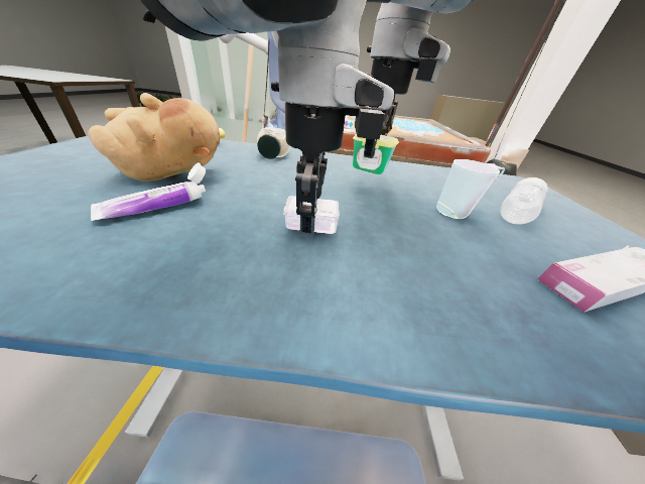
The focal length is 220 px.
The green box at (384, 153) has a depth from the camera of 17.9 in.
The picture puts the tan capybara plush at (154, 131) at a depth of 16.0 in.
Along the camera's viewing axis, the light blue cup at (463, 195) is 16.6 in out.
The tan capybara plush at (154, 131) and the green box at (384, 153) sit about 17.3 in from each other.
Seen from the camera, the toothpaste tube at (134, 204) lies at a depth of 13.6 in.
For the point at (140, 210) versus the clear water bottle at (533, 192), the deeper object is the clear water bottle at (533, 192).
